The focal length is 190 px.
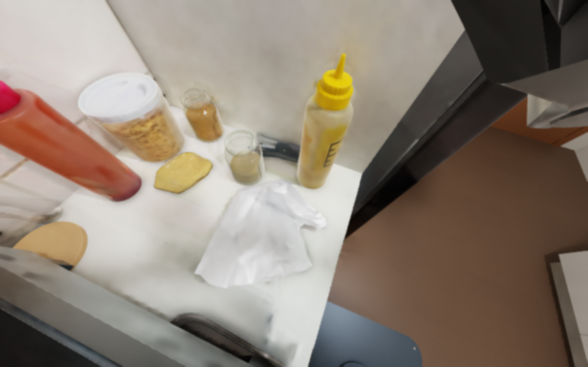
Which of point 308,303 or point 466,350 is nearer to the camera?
point 308,303

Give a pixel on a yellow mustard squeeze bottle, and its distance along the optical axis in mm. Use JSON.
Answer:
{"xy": [325, 130], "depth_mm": 302}

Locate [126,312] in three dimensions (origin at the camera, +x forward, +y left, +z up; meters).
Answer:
(0.254, 0.223, -0.172)

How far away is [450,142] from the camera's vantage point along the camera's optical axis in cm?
39.0

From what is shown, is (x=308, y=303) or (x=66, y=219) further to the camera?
(x=66, y=219)

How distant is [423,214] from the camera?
144.7 cm

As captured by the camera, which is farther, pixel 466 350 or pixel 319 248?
pixel 466 350

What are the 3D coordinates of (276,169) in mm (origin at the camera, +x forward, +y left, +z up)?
(505, 48, 37)

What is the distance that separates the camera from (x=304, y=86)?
1.195ft

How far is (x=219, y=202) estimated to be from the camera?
45.1 centimetres

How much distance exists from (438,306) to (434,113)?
133.6 centimetres

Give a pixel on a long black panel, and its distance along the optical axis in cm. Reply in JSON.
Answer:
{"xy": [426, 155], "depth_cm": 43.8}

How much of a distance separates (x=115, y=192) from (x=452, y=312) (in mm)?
1700

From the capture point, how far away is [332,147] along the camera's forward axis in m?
0.34

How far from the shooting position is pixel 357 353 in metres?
0.84

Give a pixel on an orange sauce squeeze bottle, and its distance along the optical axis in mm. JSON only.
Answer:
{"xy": [32, 124], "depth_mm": 263}

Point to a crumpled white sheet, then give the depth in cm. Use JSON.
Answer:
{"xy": [245, 249], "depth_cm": 33.9}

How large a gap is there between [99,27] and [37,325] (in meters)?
0.52

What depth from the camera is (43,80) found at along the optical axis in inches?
13.41

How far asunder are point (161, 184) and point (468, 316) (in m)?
1.72

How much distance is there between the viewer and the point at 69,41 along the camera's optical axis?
1.157 feet
